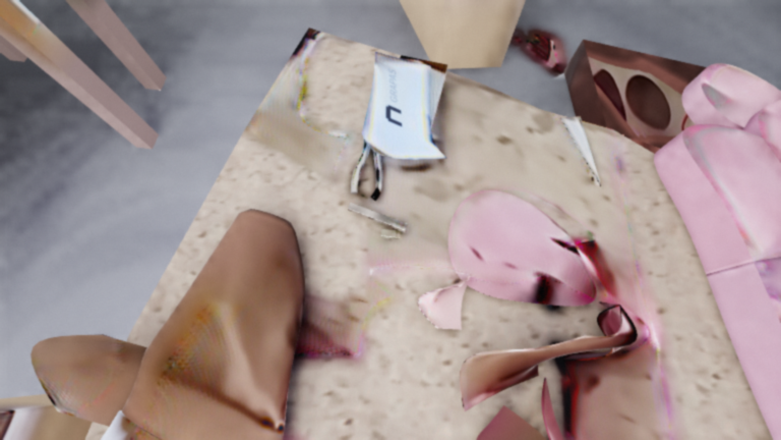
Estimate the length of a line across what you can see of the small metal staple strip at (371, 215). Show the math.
Physical size ≈ 10.6 cm
Opposite edges: (348, 206), (406, 228)
Apparent size = √((406 − 348)² + (228 − 206)²) = 62 px
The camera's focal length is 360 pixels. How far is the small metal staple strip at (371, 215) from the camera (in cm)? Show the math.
Depth = focal length × physical size ÷ apparent size = 360 × 10.6 ÷ 62 = 61.5 cm
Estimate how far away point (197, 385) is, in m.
0.44
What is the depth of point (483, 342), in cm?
54.7
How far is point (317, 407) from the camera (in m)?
0.52
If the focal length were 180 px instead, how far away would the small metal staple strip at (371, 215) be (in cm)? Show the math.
Depth = focal length × physical size ÷ apparent size = 180 × 10.6 ÷ 62 = 30.8 cm
